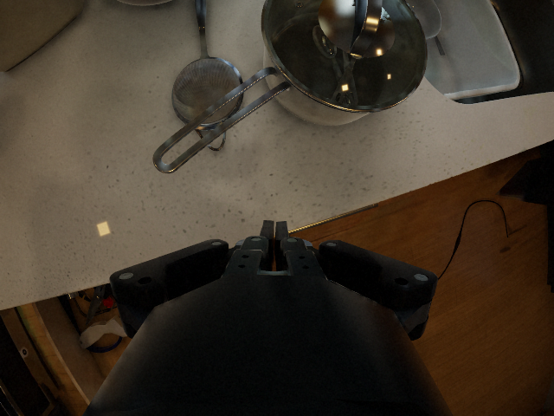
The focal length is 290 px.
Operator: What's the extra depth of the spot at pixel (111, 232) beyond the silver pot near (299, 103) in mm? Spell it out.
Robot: fifty-one millimetres
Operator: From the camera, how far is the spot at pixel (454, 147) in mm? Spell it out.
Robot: three hundred sixty-nine millimetres
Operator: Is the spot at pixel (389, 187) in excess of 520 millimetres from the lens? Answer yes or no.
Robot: no
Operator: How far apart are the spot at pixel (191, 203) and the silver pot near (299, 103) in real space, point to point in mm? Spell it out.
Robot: one hundred seventy-four millimetres
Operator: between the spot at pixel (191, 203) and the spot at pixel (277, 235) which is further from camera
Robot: the spot at pixel (191, 203)
